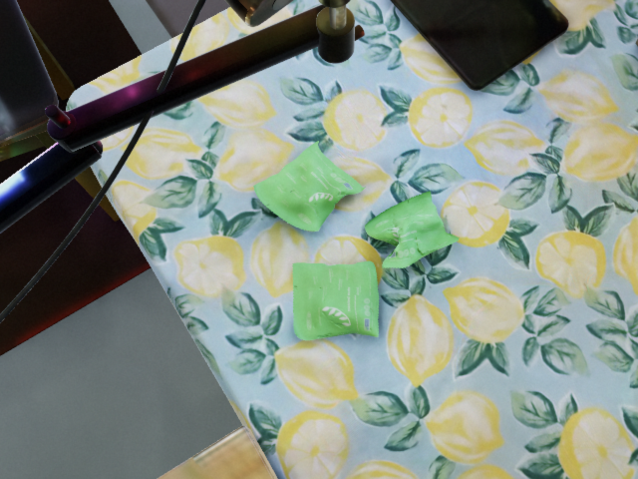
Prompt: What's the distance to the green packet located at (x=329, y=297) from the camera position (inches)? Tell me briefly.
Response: Approximately 31.6 inches.

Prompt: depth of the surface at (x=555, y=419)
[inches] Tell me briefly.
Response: Roughly 30.0 inches from the viewpoint.

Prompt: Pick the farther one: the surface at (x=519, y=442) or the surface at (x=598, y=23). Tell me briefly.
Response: The surface at (x=598, y=23) sits farther back.

